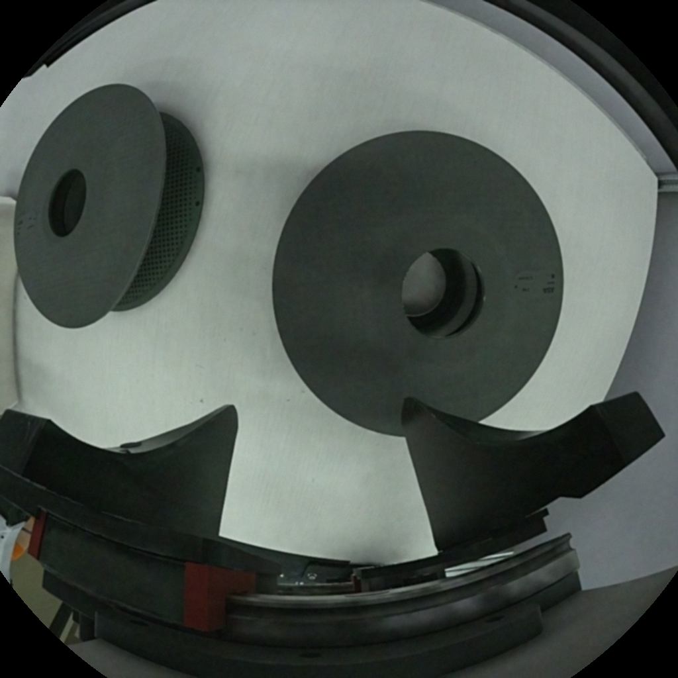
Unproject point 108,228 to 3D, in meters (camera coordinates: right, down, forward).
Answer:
(-0.154, -0.074, 0.135)

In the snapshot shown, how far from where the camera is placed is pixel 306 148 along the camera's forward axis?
18.7cm

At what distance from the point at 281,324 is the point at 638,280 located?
1.475ft

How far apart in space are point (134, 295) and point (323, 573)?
0.458 metres

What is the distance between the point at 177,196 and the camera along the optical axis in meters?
0.189

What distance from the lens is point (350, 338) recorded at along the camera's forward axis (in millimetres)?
163

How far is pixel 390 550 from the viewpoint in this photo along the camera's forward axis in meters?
0.329

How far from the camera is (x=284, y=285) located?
153 mm

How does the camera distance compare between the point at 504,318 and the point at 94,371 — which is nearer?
the point at 504,318

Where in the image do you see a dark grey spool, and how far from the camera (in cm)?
[508,295], 15.8 cm

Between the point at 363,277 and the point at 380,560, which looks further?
the point at 380,560

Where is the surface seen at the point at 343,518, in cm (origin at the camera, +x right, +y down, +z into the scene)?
(0.5, 22.0, 29.9)

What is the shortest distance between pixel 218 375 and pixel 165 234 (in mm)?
134

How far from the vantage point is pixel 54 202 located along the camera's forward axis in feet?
0.439

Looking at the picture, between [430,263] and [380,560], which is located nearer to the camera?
[430,263]

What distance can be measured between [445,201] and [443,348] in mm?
89

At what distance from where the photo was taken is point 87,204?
12.8 centimetres

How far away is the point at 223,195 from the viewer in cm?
19.5
